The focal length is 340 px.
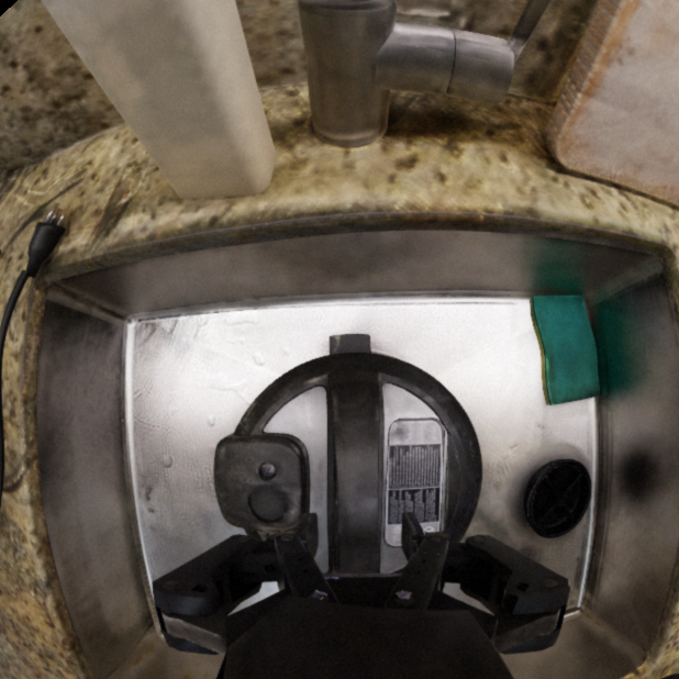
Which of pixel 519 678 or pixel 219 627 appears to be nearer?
pixel 219 627

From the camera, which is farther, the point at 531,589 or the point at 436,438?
the point at 436,438

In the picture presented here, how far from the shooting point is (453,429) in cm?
26.2

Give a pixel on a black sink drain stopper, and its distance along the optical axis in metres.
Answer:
(551,518), 0.275 metres

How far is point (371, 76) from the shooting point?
0.14 meters

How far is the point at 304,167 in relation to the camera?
0.20 metres

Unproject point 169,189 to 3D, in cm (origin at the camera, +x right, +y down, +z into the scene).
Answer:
(-11.5, -10.3, 20.0)

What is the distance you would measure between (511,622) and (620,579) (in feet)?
1.03

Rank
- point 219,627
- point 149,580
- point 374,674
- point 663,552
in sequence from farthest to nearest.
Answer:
point 149,580, point 663,552, point 219,627, point 374,674

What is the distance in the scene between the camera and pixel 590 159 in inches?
6.79

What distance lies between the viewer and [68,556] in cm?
18.8

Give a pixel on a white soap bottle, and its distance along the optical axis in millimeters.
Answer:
(193, 96), 114 millimeters

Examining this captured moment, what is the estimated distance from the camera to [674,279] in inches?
7.27

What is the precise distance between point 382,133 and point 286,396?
0.684 ft

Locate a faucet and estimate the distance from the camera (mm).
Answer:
(346, 95), 155 mm

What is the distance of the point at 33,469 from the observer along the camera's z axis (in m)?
0.18

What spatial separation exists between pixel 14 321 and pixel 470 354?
414 millimetres

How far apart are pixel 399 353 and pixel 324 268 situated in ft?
0.38

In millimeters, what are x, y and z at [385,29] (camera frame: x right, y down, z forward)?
(19, -149, 117)

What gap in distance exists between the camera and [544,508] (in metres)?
0.27
